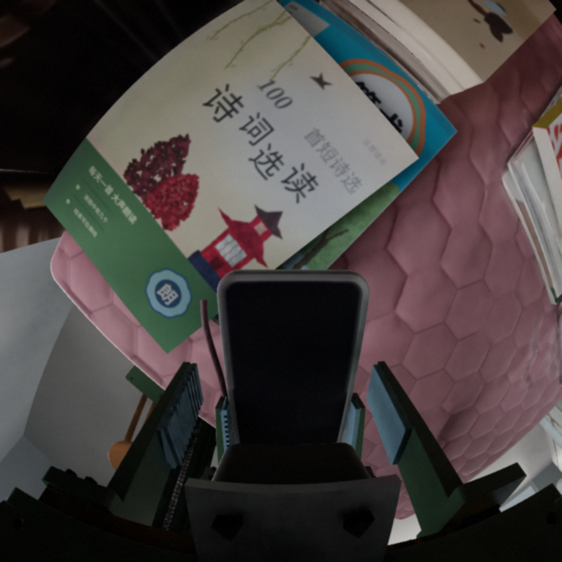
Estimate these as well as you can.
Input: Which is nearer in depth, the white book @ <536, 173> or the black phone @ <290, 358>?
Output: black phone
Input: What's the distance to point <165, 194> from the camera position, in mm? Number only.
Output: 192
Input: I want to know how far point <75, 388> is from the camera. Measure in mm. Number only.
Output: 1155
